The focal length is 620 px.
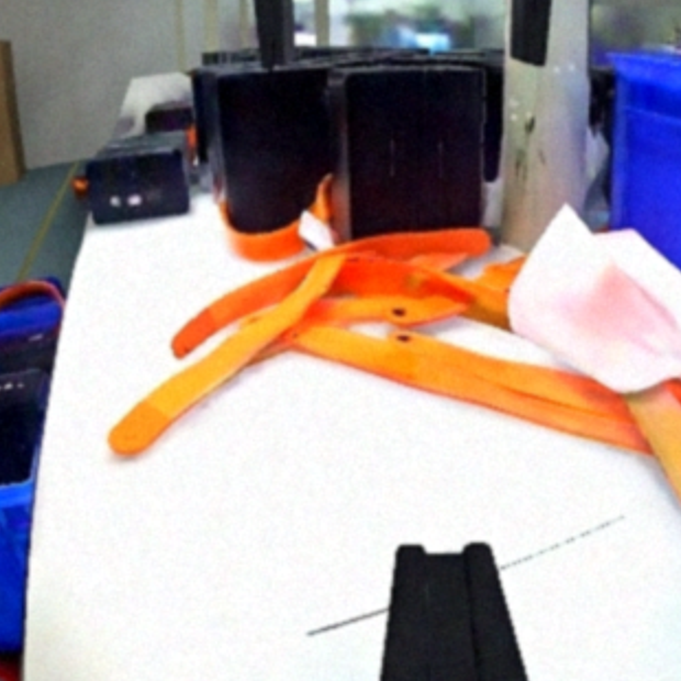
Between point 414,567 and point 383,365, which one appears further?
point 383,365

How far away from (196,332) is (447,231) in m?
0.199

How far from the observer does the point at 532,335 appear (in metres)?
0.305

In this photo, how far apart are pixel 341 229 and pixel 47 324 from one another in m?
0.419

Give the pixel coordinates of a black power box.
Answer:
[152,174]

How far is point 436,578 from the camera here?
0.261ft

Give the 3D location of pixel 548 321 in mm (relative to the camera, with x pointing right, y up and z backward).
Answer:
(103, 9, -298)

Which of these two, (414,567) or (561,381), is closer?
(414,567)

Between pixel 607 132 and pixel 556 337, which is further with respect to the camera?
pixel 607 132

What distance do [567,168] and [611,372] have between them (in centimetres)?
20.2

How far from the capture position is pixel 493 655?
65 millimetres

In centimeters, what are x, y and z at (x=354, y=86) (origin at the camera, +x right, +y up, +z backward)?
(0.7, 17.0, -39.6)

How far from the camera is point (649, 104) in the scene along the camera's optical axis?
0.320m

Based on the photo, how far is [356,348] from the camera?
341 mm

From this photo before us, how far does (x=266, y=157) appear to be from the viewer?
19.83 inches

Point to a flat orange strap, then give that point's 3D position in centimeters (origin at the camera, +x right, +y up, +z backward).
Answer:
(392, 363), at (2.7, -1.2, -32.7)

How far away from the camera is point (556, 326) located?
29.5 centimetres

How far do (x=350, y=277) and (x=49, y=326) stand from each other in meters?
0.449

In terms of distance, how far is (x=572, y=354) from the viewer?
0.931ft
